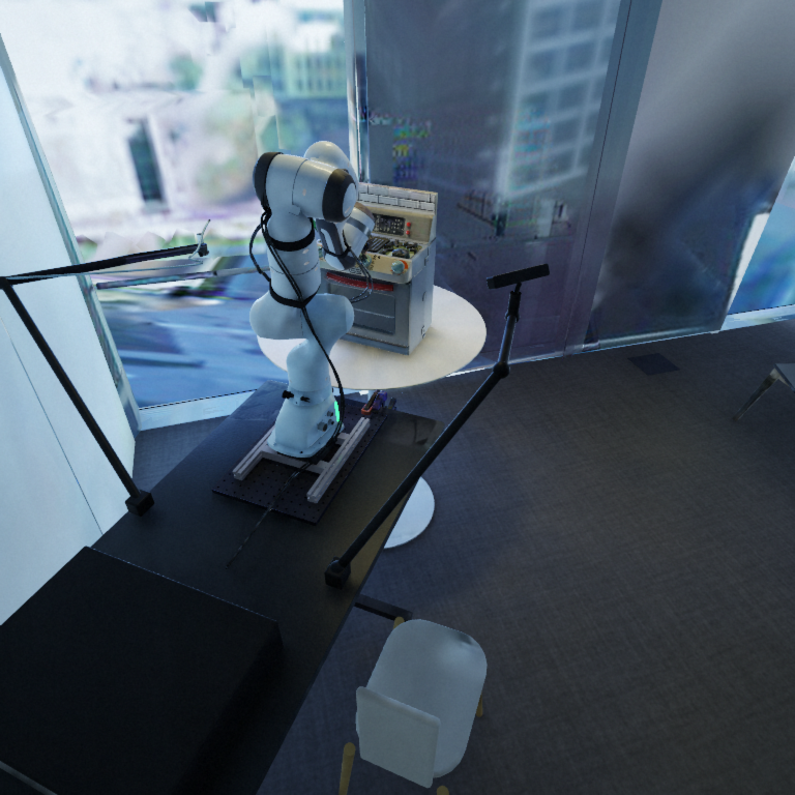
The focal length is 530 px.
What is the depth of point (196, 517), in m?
1.320
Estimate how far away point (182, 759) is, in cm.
81.8
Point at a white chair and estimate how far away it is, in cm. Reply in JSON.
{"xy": [446, 675], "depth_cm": 164.9}
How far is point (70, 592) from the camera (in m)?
1.051
